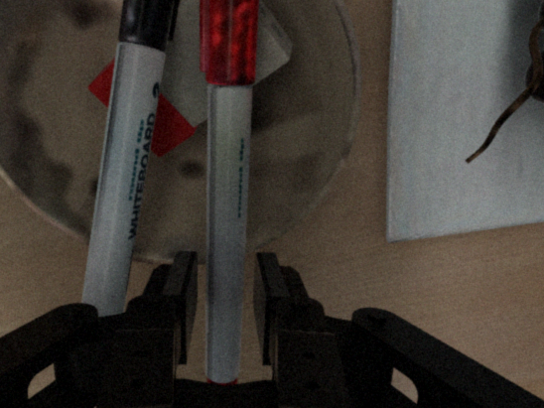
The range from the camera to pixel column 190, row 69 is 16 cm.
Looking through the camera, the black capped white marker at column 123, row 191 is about 14 cm away.
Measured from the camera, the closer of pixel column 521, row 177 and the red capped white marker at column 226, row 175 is the red capped white marker at column 226, row 175.
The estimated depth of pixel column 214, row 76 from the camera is 13 cm.
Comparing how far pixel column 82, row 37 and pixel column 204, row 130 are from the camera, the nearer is pixel column 82, row 37.
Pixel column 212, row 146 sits 14 cm from the camera.
